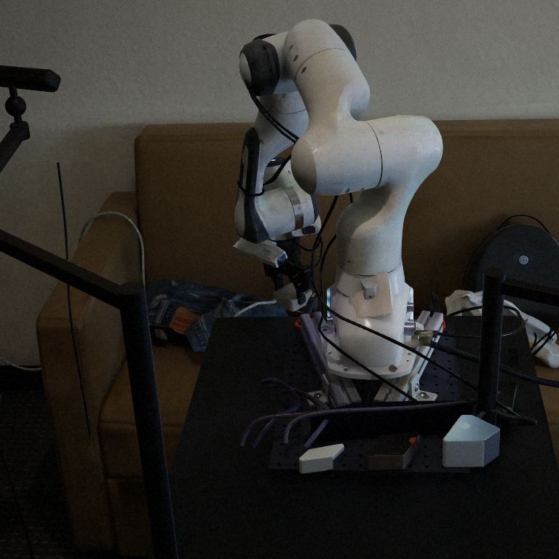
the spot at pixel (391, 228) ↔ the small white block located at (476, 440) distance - 0.37 metres
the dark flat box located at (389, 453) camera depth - 1.60 metres
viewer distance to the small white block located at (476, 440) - 1.59 metres
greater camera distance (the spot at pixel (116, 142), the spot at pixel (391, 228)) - the spot at pixel (116, 142)
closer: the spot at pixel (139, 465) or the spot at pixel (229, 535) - the spot at pixel (229, 535)
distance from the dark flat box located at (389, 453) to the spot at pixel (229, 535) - 0.27 metres
